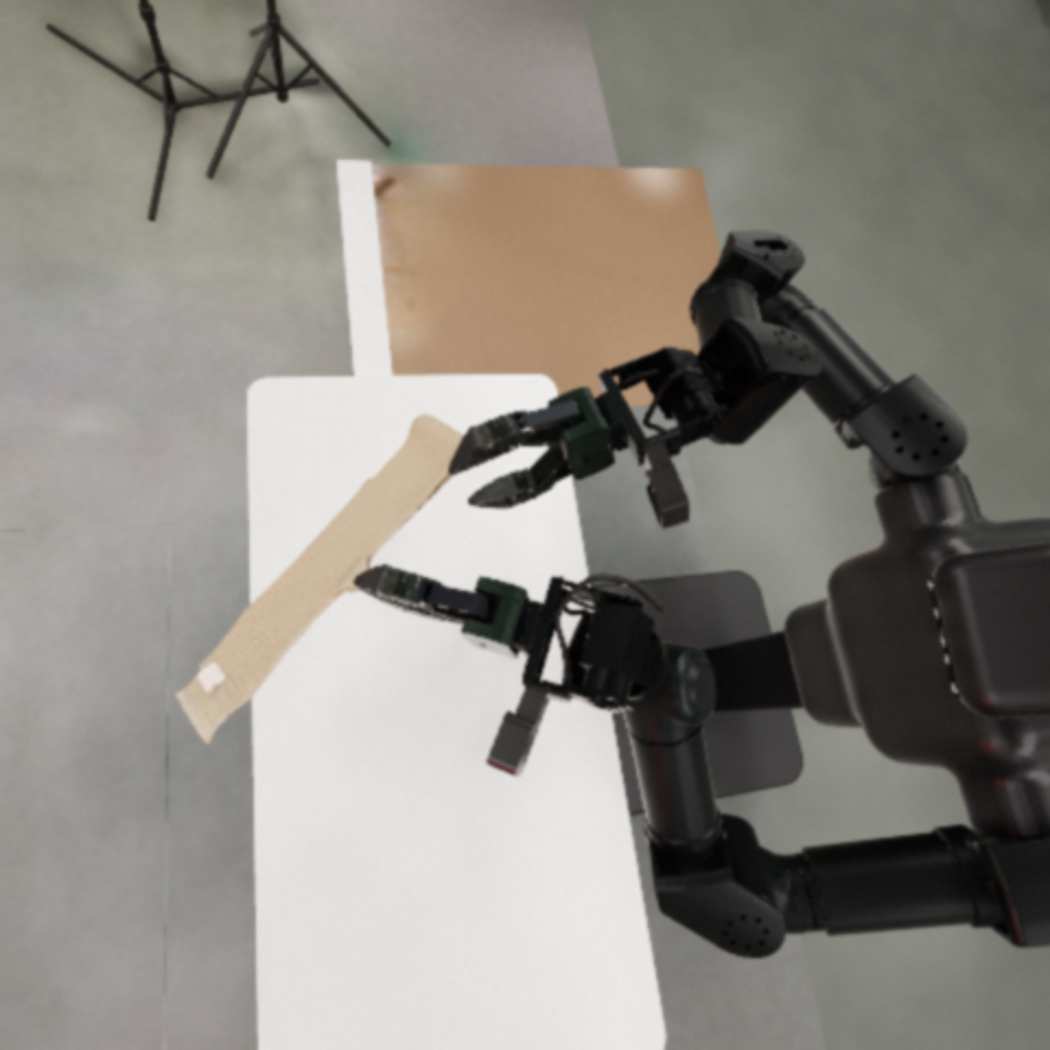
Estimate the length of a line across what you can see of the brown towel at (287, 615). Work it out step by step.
Physical span ≈ 40.0 cm
Opposite edges: (192, 722), (454, 429)
Span in pixels = √((454 - 192)² + (722 - 429)²) = 393 px
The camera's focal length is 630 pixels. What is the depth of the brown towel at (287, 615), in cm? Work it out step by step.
Depth = focal length × physical span / span in pixels = 630 × 40.0 / 393 = 64.1 cm
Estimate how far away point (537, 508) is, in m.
1.211
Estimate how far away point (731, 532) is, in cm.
219.5
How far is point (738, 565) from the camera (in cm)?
216.1
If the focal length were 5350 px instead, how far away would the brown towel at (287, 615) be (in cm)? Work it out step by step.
Depth = focal length × physical span / span in pixels = 5350 × 40.0 / 393 = 544.5 cm
